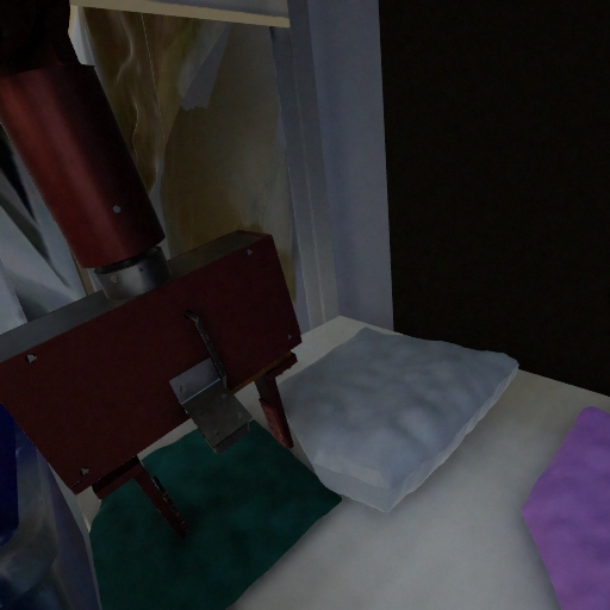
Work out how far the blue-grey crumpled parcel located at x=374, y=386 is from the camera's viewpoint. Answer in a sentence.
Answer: The distance between the lens and the blue-grey crumpled parcel located at x=374, y=386 is 12.1 in.
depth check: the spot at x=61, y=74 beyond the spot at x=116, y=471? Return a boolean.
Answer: false
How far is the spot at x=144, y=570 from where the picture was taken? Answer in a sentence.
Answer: Measured from the camera, the spot at x=144, y=570 is 9.8 in away.
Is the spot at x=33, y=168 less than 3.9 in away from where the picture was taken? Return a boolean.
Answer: false
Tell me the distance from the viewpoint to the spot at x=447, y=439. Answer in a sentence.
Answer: The spot at x=447, y=439 sits 10.4 in from the camera.
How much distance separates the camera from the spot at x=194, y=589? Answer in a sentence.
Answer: In this image, the depth of the spot at x=194, y=589 is roughly 9.3 in.
